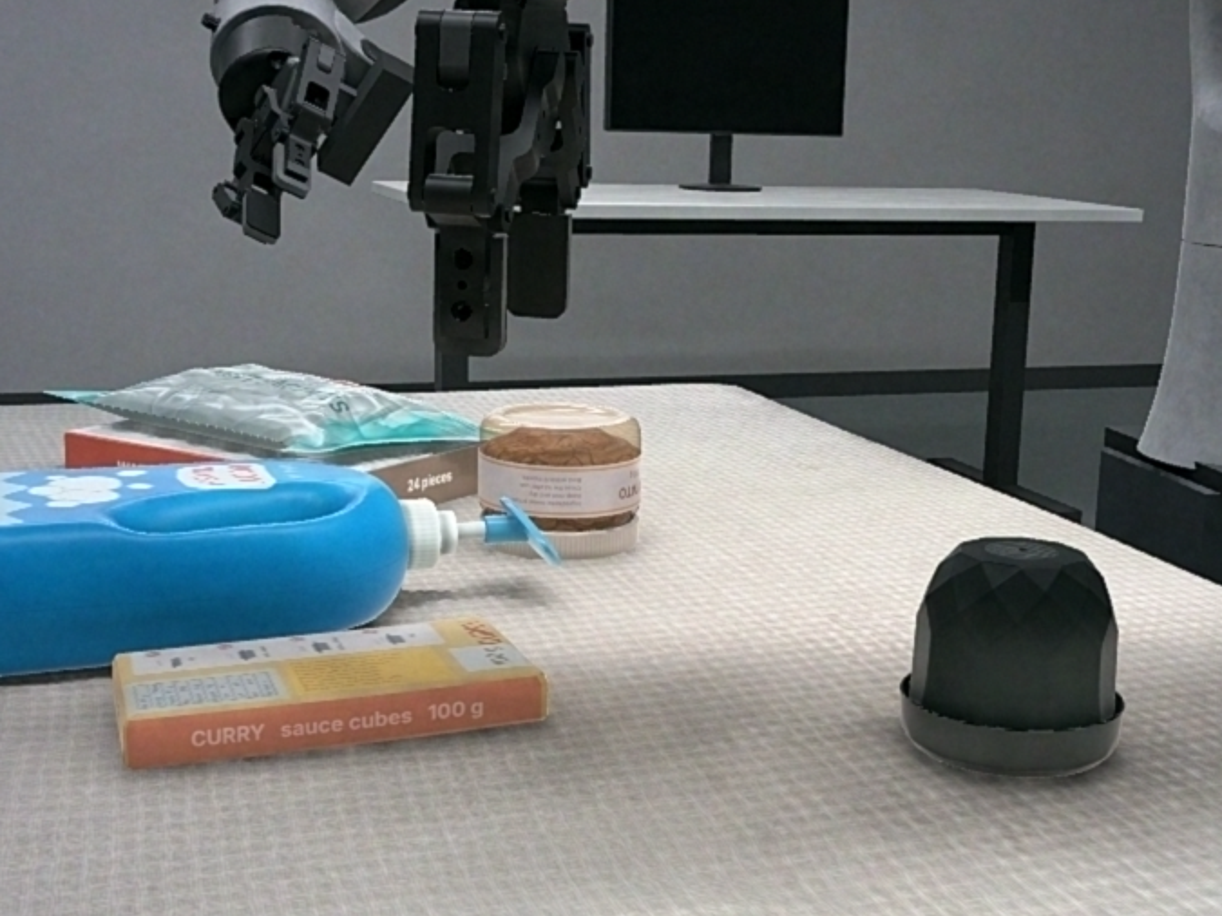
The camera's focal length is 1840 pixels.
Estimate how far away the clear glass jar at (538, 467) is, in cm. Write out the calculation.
Real size ≈ 8.2 cm
Edge pixels: (478, 467), (640, 467)
Size in the image = 640 - 478 = 162 px
Depth = focal length * real size / size in the image = 1840 * 8.2 / 162 = 93.1 cm
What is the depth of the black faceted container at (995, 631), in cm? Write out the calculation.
Real size ≈ 7.1 cm
Edge pixels: (916, 627), (1118, 638)
Size in the image = sqrt((1118 - 916)^2 + (638 - 627)^2) = 202 px
Depth = focal length * real size / size in the image = 1840 * 7.1 / 202 = 64.7 cm
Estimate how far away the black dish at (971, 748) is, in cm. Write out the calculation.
Real size ≈ 7.6 cm
Edge pixels: (901, 720), (1118, 739)
Size in the image = sqrt((1118 - 901)^2 + (739 - 720)^2) = 218 px
Depth = focal length * real size / size in the image = 1840 * 7.6 / 218 = 64.1 cm
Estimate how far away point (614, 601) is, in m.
0.847
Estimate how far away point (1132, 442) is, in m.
1.245
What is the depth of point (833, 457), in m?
1.202
